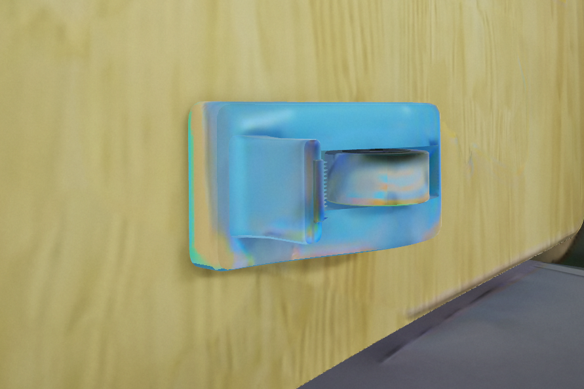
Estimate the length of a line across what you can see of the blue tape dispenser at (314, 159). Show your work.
Physical size ≈ 5.4 cm
Edges: (314, 102), (315, 257)
Apparent size = √((315 − 314)² + (257 − 102)²) = 155 px
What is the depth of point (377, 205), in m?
0.20
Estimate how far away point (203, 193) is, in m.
0.19
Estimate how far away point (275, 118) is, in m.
0.20
